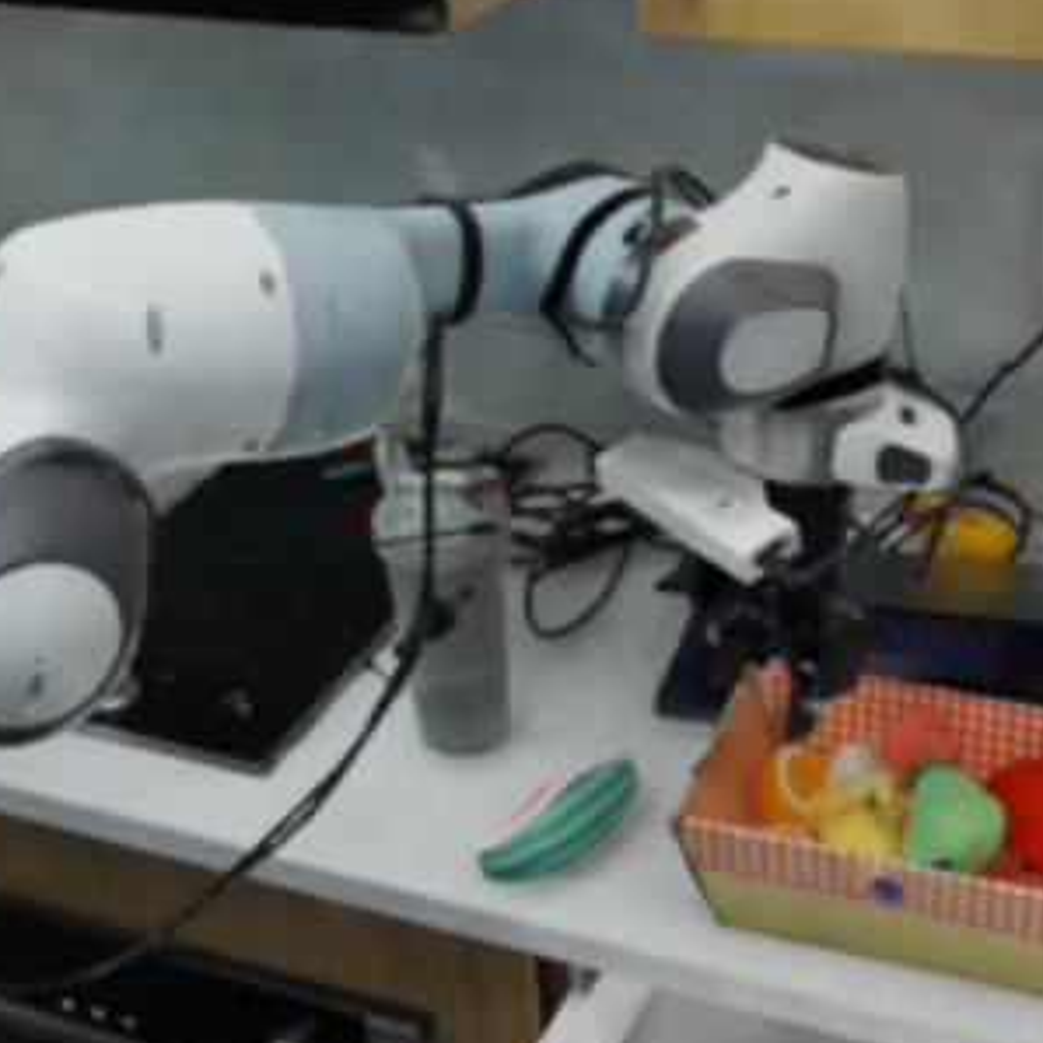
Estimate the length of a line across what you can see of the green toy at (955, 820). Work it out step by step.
True size ≈ 6.0 cm
Edges: (906, 809), (1003, 831)
Size in pixels = sqrt((1003 - 906)^2 + (831 - 809)^2) = 99 px
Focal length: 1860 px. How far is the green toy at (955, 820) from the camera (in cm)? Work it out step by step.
Distance = focal length * true size / size in pixels = 1860 * 6.0 / 99 = 112.7 cm
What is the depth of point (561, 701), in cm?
141.3
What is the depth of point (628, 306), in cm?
90.6
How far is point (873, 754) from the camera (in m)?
1.22
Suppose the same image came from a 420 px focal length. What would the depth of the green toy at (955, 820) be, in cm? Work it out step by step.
Distance = focal length * true size / size in pixels = 420 * 6.0 / 99 = 25.5 cm
